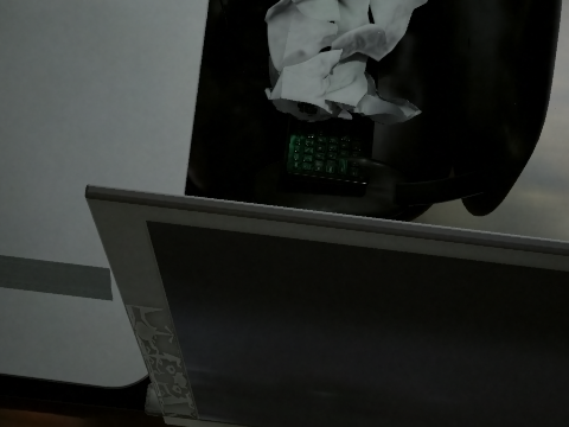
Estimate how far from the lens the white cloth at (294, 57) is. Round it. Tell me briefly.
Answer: Roughly 4.0 meters from the viewpoint.
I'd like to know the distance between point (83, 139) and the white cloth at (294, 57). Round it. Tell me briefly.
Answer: 0.4 meters
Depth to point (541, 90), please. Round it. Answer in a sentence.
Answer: I'd say 3.7 meters.
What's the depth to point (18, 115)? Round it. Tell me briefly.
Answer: About 3.9 meters.
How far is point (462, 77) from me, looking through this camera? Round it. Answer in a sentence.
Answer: I'd say 4.0 meters.
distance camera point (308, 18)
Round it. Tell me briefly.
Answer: About 4.0 meters.
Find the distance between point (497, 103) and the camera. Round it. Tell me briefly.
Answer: Estimated at 3.8 meters.
